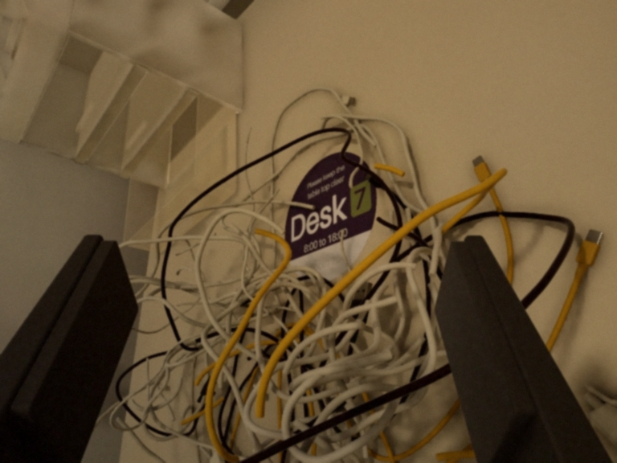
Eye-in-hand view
d(the point at (267, 178), the yellow usb cable @ (588, 256)) - 13.7in
camera-nearest of the yellow usb cable @ (588, 256) and the point at (267, 178) - the yellow usb cable @ (588, 256)
dist the point at (593, 446) to the point at (85, 22) - 22.6in
the point at (471, 104) → the point at (606, 171) length - 4.2in
farther object (the point at (224, 406) | the point at (593, 446)) - the point at (224, 406)
